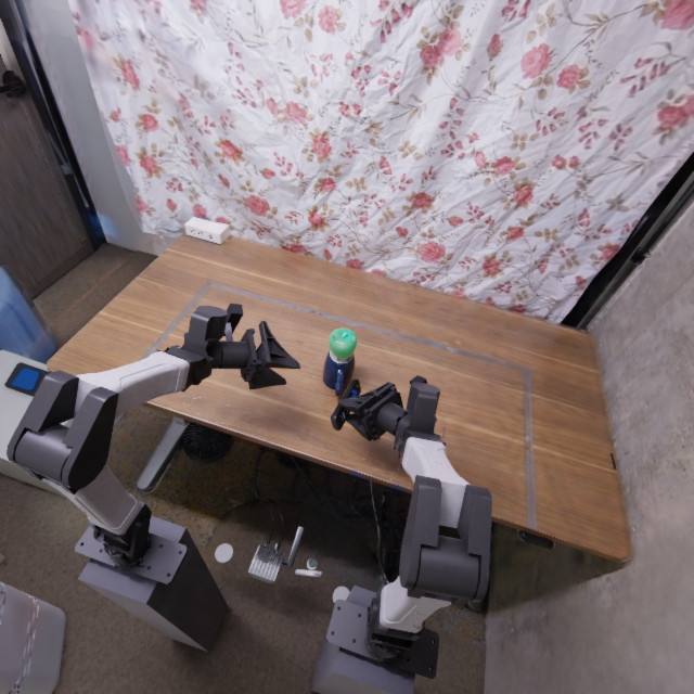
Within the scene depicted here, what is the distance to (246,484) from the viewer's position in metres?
1.789

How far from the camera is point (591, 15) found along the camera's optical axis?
860mm

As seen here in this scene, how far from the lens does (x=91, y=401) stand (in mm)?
504

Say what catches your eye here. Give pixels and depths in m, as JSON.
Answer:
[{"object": "green apple", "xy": [338, 341], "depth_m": 0.996}, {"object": "white power socket box", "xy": [200, 226], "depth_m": 1.455}]

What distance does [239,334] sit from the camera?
3.947 ft

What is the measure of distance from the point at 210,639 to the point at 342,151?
1.592m

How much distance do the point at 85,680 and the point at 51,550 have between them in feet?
1.530

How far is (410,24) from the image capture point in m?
0.929

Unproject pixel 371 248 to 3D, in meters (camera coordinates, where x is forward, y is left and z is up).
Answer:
(1.390, -0.083, 0.333)

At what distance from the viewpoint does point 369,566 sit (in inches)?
64.10

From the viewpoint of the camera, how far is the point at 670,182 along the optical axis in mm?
1070

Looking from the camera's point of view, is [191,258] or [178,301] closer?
[178,301]

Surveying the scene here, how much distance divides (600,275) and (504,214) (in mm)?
391

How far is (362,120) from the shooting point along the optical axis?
1.093m

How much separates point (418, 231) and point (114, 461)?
5.212ft

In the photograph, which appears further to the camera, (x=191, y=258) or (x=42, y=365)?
(x=42, y=365)

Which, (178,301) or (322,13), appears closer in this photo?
(322,13)

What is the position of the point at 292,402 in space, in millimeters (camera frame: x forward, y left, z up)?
(1069, 143, -146)
